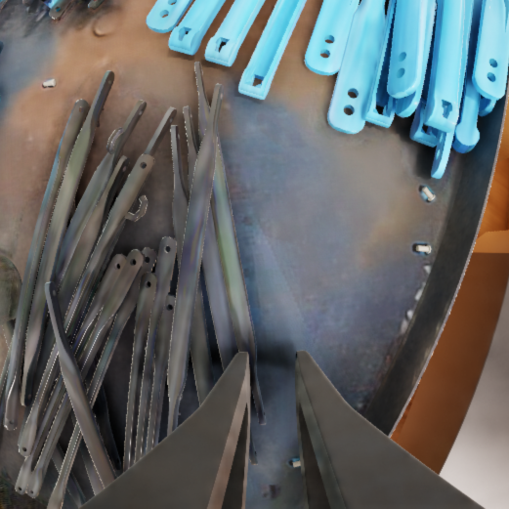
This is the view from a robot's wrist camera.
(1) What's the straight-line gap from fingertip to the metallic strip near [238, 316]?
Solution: approx. 1.8cm
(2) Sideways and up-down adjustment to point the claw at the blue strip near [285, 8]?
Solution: 0.5cm right, then 10.3cm up
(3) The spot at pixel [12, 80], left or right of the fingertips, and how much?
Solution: 10.5cm left
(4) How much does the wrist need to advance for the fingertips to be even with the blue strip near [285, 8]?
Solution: approx. 5.3cm
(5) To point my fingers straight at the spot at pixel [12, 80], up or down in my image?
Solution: up
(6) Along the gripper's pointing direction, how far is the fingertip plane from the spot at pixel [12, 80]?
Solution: approx. 5.4cm
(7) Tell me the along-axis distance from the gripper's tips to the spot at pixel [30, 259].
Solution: approx. 1.1cm
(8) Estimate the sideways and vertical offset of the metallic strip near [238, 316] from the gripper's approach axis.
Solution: 1.0cm left, then 1.2cm up
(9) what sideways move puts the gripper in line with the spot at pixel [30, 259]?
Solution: 7.7cm left
